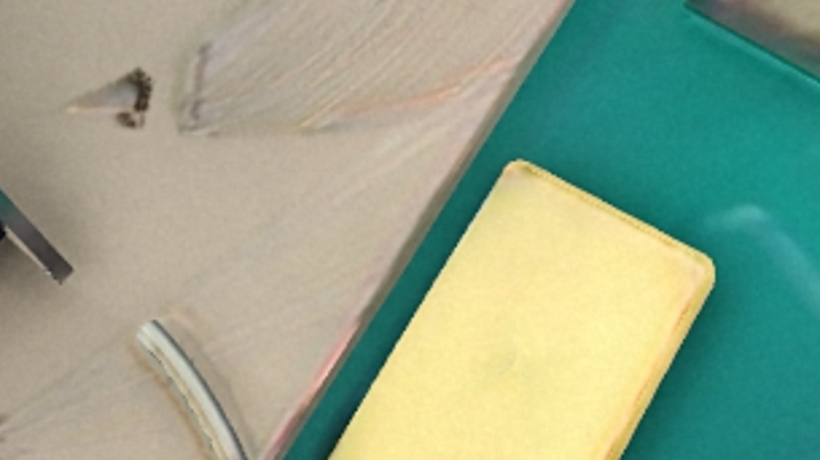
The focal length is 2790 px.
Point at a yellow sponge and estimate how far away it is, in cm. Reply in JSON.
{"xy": [528, 278], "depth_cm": 45.7}
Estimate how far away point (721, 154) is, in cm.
47.3
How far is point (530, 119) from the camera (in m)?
0.48
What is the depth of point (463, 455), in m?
0.45
